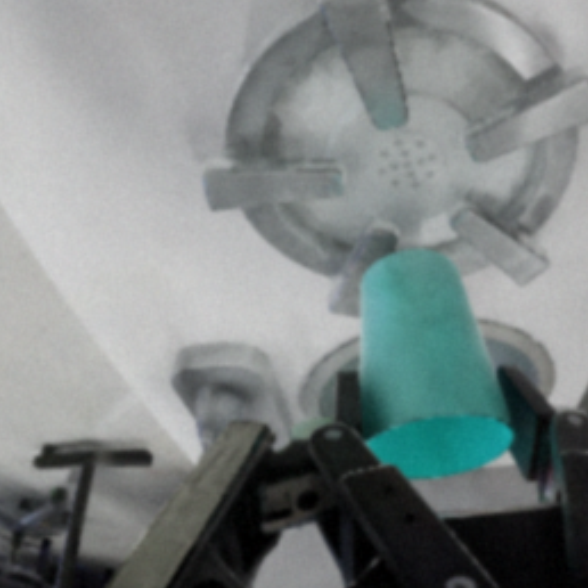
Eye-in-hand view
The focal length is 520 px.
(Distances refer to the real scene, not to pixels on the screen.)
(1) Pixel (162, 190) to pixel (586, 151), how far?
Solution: 172 millimeters
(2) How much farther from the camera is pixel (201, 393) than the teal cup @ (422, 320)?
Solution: 132 millimeters
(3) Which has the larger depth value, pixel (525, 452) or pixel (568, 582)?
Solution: Pixel (525, 452)
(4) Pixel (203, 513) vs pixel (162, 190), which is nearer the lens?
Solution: Pixel (203, 513)
